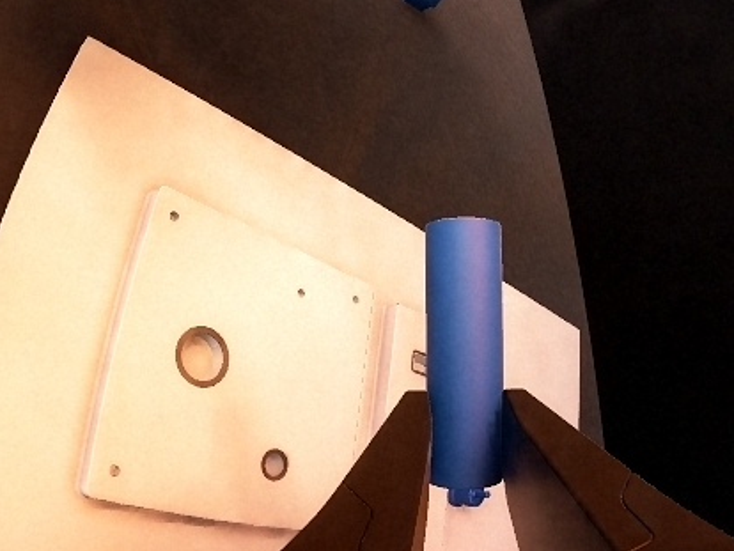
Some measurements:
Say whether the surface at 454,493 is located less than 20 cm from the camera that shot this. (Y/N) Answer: N
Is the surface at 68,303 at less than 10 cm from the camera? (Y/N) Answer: N
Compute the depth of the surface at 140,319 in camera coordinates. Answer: 18.5 cm
